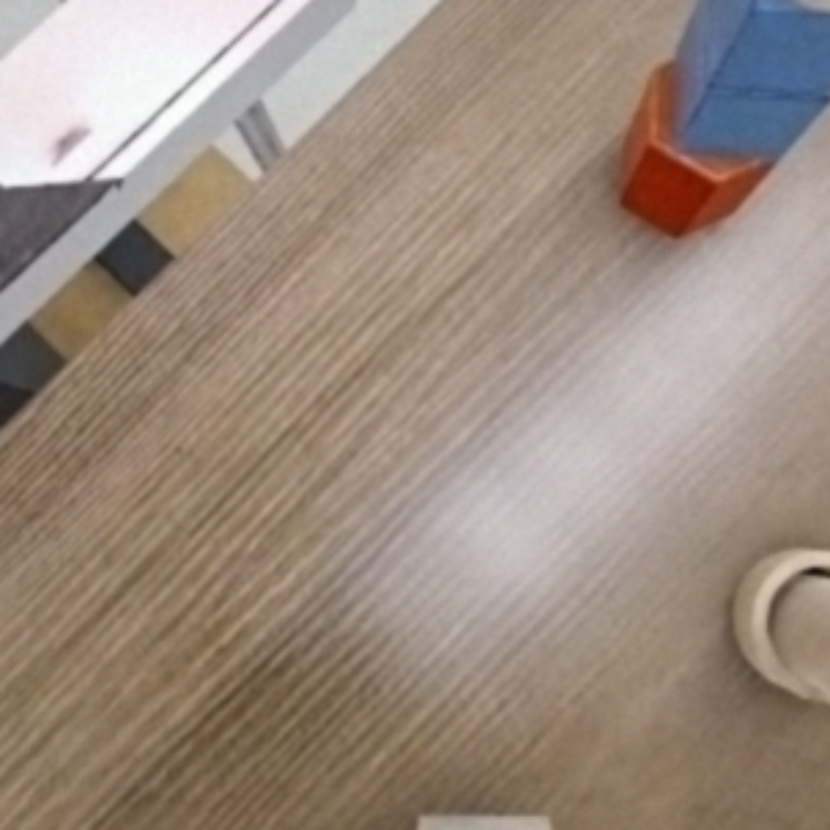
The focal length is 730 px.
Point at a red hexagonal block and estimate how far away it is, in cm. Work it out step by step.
Pixel: (661, 190)
Edge pixels: (633, 120), (731, 215)
Size in the image = sqrt((731 - 633)**2 + (215 - 120)**2) = 136 px
Physical size ~ 4.3 cm
Distance = focal length * physical size / size in the image = 730 * 4.3 / 136 = 23.1 cm
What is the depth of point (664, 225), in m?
0.23
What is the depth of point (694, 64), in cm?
17.7
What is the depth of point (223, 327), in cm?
23.2
